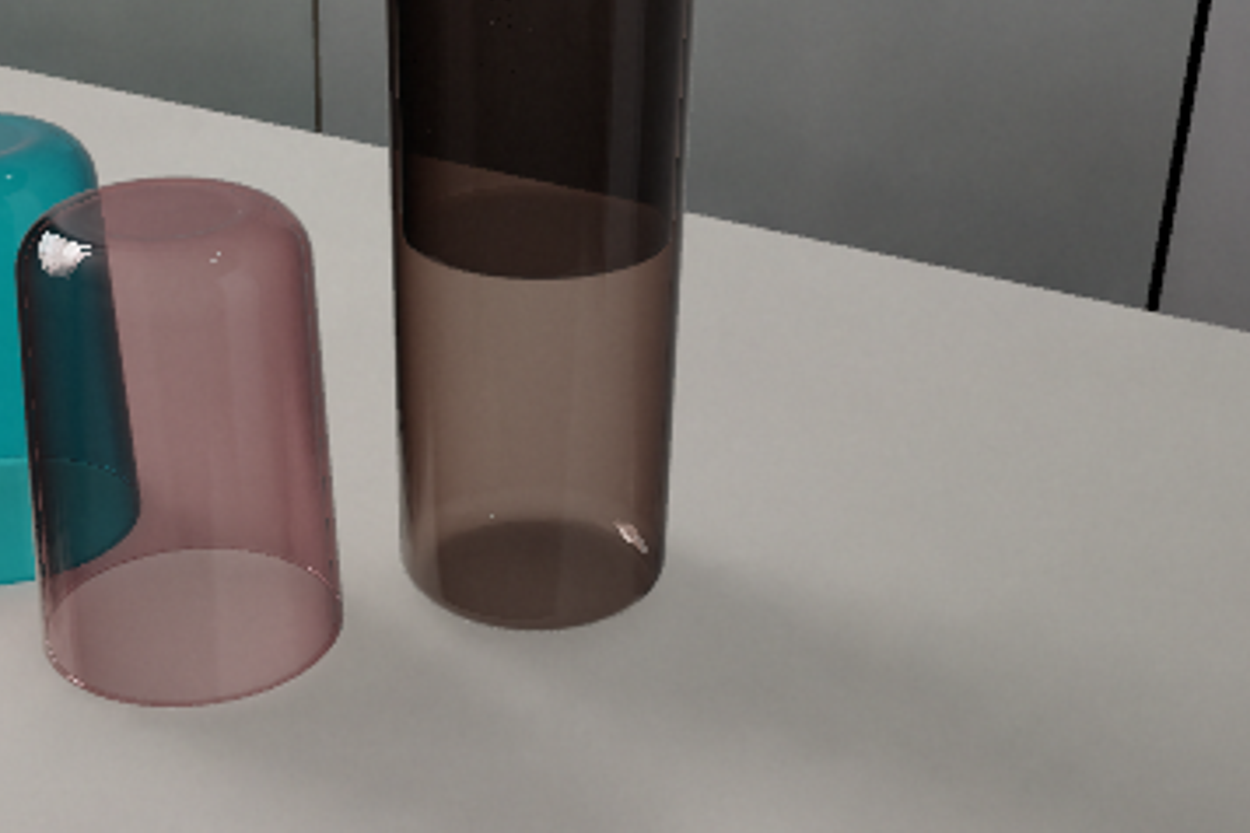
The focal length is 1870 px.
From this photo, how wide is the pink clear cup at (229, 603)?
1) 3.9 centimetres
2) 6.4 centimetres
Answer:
2
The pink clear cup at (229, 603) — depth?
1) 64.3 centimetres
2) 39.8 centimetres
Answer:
2
